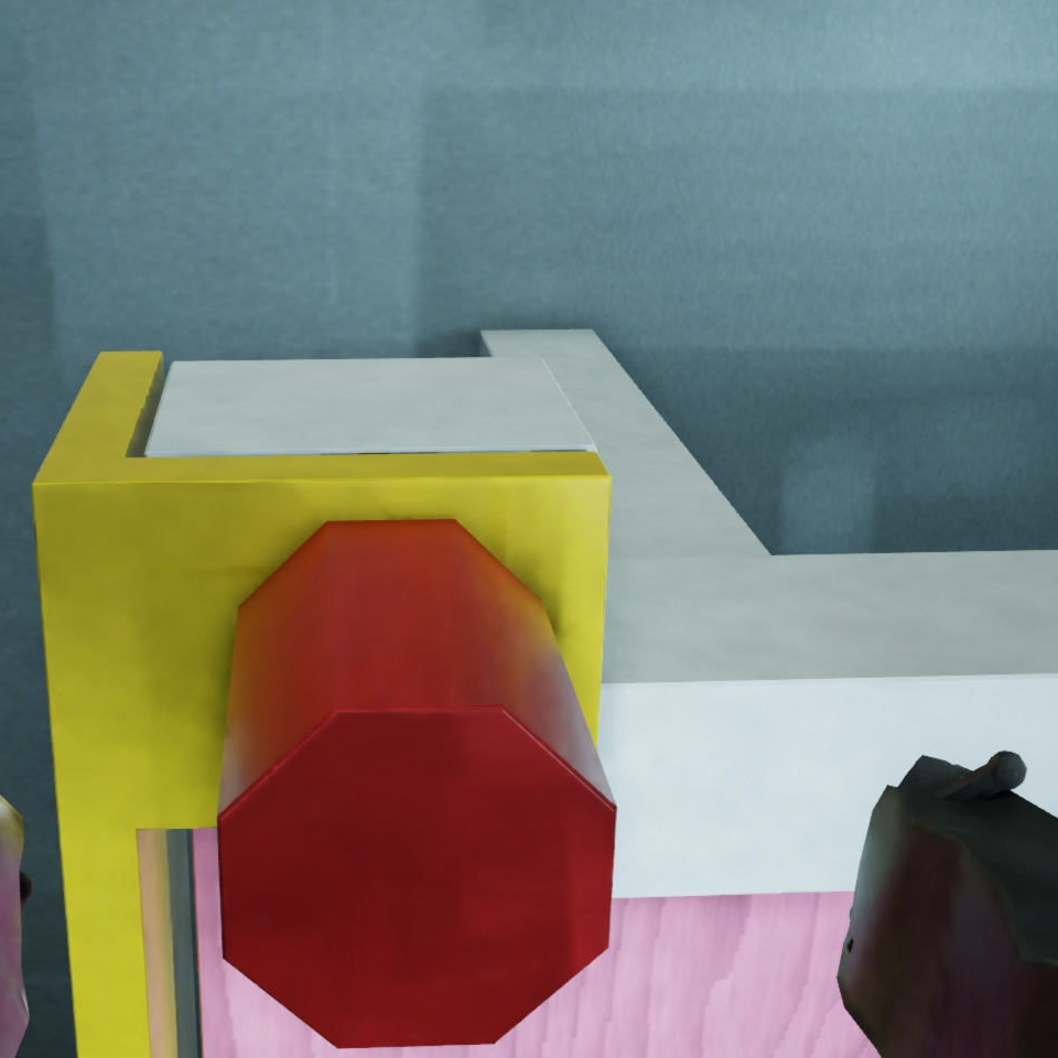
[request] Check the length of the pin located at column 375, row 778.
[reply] 35 mm
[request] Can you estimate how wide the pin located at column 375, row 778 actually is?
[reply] 22 mm
